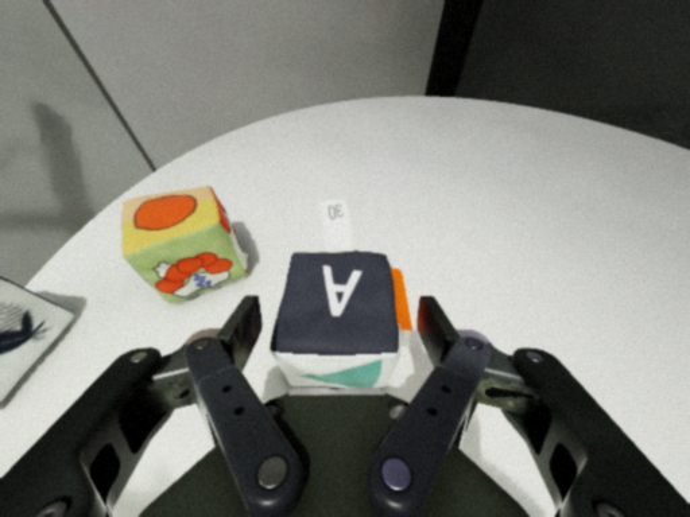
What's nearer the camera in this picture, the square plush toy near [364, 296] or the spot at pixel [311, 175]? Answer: The square plush toy near [364, 296]
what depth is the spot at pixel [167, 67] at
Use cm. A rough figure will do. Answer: About 66 centimetres
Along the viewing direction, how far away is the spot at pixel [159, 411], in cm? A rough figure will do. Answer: About 9 centimetres
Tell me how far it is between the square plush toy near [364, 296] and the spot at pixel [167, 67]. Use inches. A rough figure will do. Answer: About 33 inches
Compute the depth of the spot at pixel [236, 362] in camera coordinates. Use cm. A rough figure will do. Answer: About 11 centimetres
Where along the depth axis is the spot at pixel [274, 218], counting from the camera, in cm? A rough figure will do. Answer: About 33 centimetres
